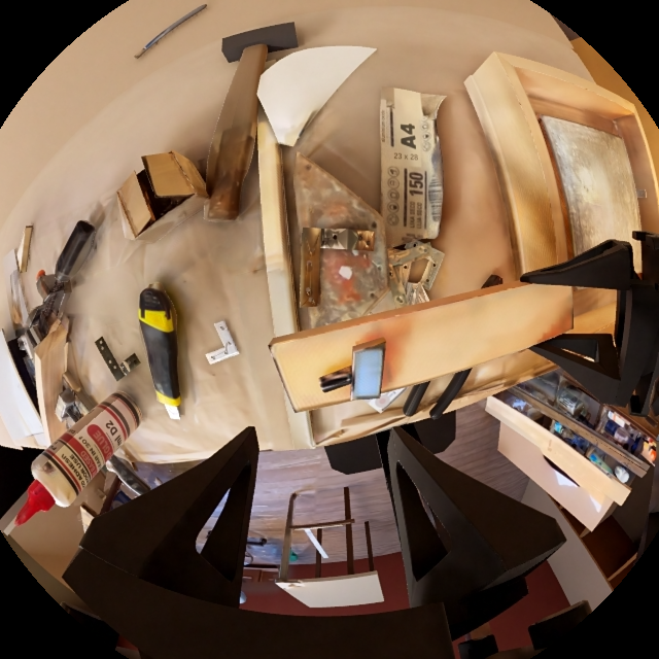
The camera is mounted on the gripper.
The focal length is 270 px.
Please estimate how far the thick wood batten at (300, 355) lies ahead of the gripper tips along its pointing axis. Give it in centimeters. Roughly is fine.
About 5 cm.
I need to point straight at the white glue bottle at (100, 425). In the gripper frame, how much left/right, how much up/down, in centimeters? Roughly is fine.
Left 27 cm and down 11 cm.
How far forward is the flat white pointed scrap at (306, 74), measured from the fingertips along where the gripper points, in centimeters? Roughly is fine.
About 18 cm.
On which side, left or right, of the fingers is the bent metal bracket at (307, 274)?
Left.
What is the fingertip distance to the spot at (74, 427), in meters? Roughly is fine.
About 0.31 m.
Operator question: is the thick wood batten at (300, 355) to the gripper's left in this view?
Yes.
